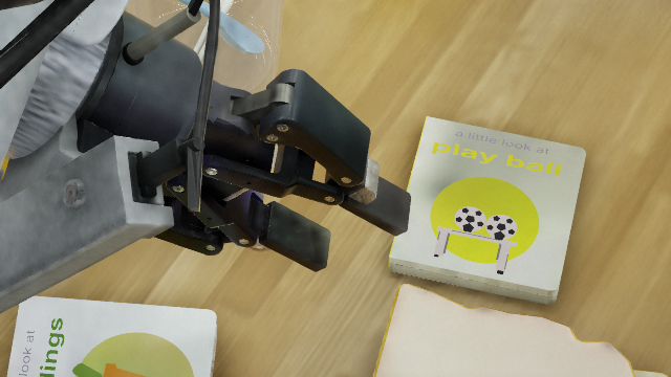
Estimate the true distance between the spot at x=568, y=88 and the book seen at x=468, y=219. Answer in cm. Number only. 12.3
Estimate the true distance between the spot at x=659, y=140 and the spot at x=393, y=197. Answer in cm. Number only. 25.2
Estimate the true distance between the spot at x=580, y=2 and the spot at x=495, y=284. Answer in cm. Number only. 21.9
